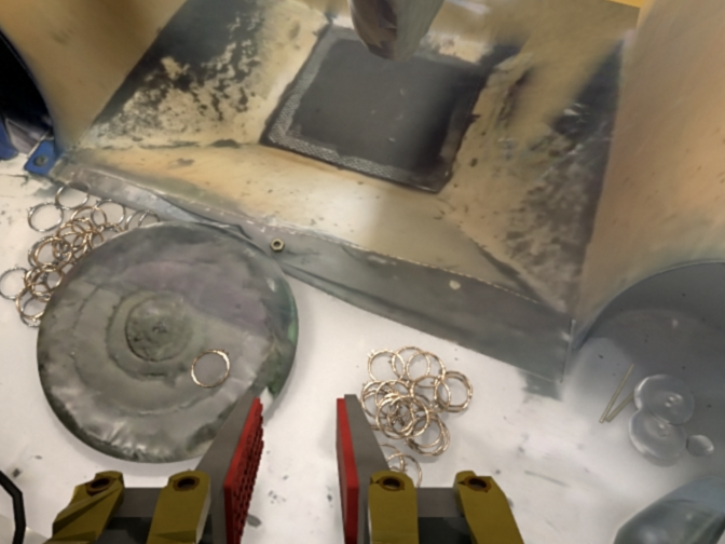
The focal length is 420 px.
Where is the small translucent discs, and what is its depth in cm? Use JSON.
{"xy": [647, 427], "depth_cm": 20.0}
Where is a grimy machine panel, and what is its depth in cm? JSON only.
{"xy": [534, 132], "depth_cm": 29.6}
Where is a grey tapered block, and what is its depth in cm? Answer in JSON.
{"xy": [655, 533], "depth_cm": 16.9}
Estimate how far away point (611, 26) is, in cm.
31.4
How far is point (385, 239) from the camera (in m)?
0.252
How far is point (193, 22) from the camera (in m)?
0.317
